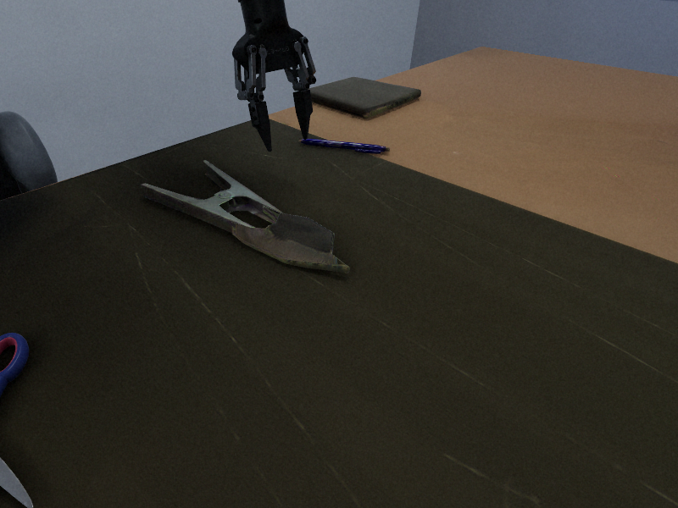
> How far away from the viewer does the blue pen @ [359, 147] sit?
about 686 mm
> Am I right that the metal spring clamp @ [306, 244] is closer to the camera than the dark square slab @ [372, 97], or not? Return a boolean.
true
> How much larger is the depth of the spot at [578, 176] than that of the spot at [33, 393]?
about 355 mm
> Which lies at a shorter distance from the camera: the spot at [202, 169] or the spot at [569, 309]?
the spot at [569, 309]
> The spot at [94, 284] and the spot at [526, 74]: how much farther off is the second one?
about 737 mm
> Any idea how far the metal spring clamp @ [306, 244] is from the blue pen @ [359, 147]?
about 303 mm
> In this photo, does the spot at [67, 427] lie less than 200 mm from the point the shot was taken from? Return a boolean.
false
